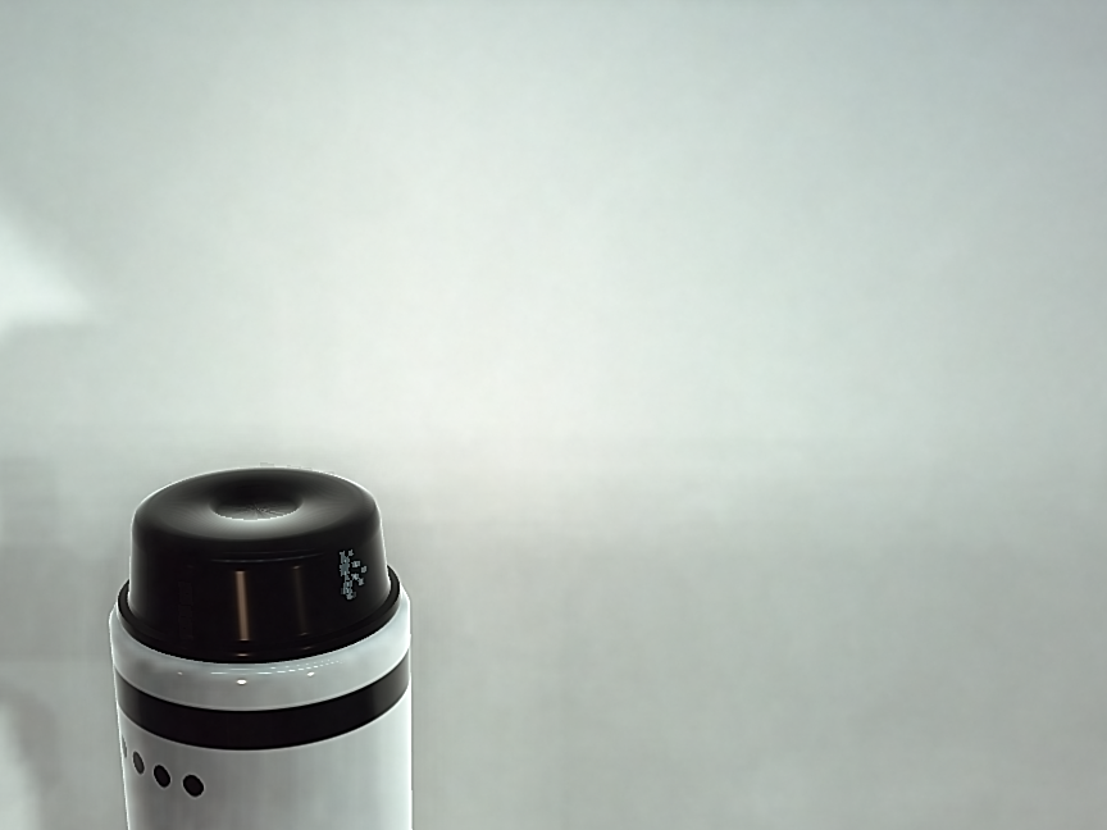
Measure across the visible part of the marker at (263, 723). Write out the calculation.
Physical span ≈ 1.5 cm
Opposite edges: (119, 724), (411, 722)
Apparent span = √((411 - 119)² + (724 - 722)²) = 292 px
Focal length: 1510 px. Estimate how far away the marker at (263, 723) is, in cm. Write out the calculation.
Distance from the camera = focal length · physical span / apparent span = 1510 · 1.5 / 292 = 7.8 cm
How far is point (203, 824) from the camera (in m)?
0.075
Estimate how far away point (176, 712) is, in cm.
7.3
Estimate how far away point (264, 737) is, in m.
0.073
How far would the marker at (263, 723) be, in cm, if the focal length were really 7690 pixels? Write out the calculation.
Distance from the camera = focal length · physical span / apparent span = 7690 · 1.5 / 292 = 39.5 cm
